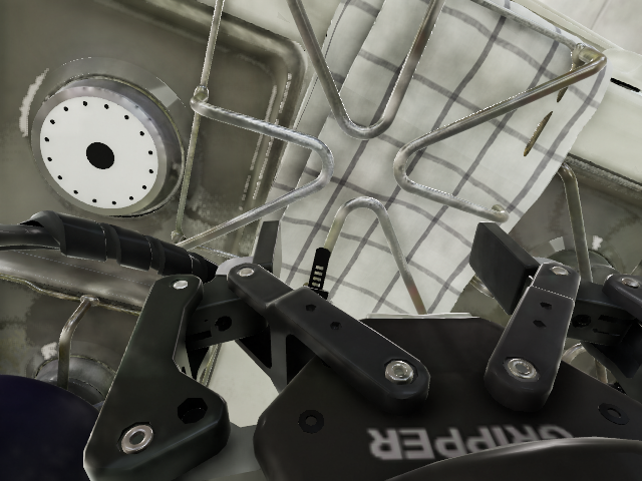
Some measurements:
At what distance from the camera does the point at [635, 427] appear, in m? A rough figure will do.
Close to 0.07 m.
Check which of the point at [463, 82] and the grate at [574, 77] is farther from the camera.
The farther one is the point at [463, 82].
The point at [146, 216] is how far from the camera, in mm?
Roughly 280 mm.
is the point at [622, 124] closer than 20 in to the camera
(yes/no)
Yes.
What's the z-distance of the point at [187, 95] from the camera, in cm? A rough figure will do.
The camera is 26 cm from the point at [187, 95].
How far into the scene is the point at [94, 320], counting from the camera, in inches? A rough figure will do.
I'd estimate 13 in.
